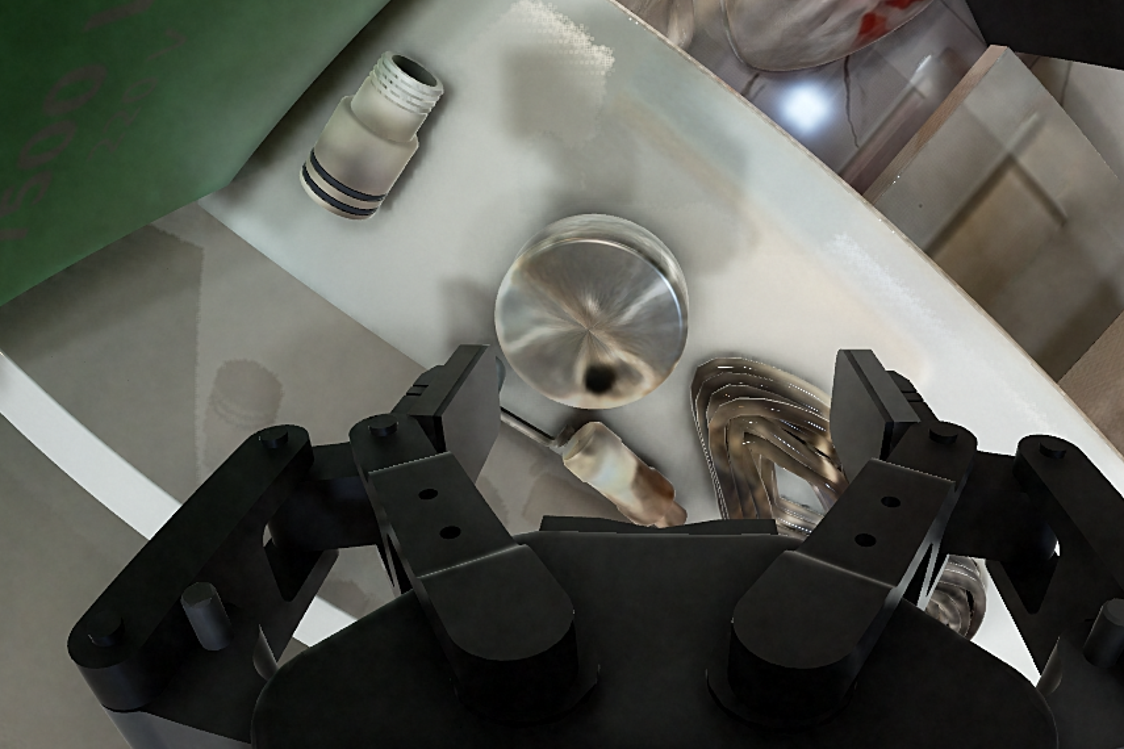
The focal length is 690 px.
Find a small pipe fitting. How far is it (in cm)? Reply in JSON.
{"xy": [374, 129], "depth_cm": 16.4}
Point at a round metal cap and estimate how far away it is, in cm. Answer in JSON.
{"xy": [601, 321], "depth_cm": 19.0}
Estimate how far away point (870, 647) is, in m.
0.061
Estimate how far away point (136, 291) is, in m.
0.153
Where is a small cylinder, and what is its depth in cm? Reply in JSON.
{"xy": [643, 482], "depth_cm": 21.9}
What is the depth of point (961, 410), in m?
0.224
